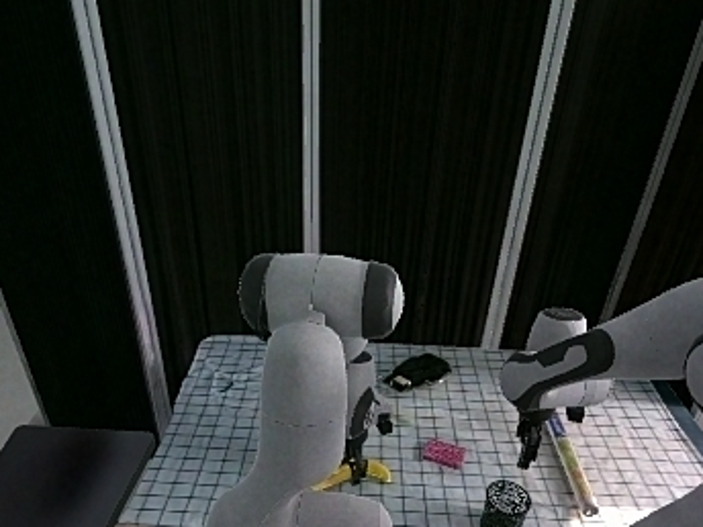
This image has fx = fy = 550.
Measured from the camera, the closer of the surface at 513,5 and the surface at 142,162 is the surface at 513,5.
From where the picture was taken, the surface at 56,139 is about 158 centimetres away.
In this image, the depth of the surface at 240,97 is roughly 165 centimetres.
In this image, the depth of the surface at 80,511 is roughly 140 centimetres.
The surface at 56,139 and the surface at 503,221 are 130 centimetres apart.
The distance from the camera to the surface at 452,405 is 148 centimetres.
